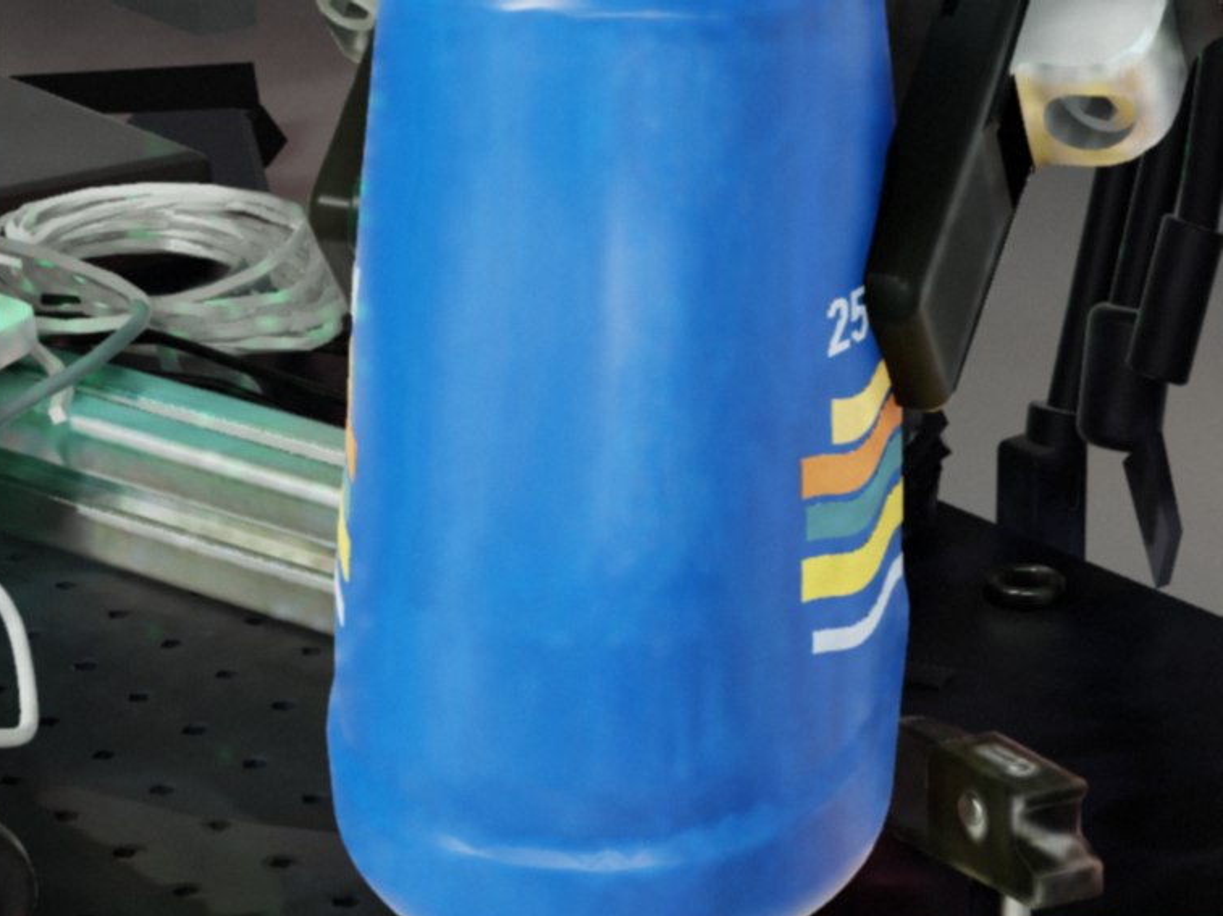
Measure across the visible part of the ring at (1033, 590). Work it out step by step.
True span ≈ 2.1 cm
Opposite edges: (982, 588), (1064, 588)
Span in pixels = 1064 - 982 = 82 px
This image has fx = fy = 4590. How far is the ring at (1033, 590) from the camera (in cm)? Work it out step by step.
Distance from the camera = focal length × true span / span in pixels = 4590 × 2.1 / 82 = 117.5 cm
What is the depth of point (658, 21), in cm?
37.9
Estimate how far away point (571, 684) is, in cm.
38.9
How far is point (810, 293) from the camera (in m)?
0.39
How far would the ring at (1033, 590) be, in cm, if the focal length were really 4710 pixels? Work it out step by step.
Distance from the camera = focal length × true span / span in pixels = 4710 × 2.1 / 82 = 120.6 cm
